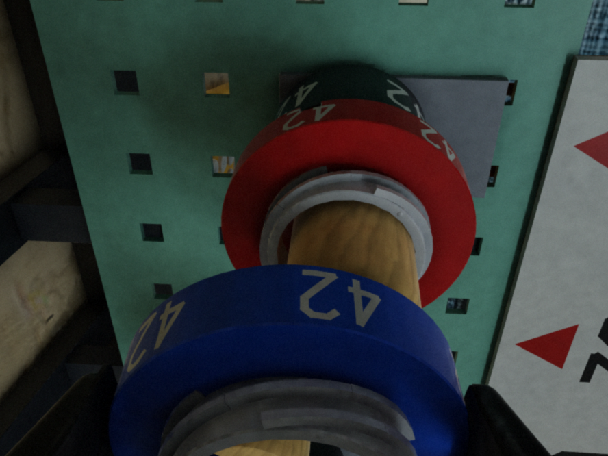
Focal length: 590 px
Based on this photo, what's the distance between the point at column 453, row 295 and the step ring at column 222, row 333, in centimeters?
16.8 centimeters.
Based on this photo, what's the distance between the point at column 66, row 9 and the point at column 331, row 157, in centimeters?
10.2 centimeters.
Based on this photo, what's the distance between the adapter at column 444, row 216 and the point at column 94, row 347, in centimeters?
20.6 centimeters.
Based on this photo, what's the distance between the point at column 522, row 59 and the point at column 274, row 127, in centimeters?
8.6 centimeters.
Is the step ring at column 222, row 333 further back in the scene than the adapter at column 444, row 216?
Nope.
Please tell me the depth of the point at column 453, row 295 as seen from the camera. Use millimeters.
235 millimeters.
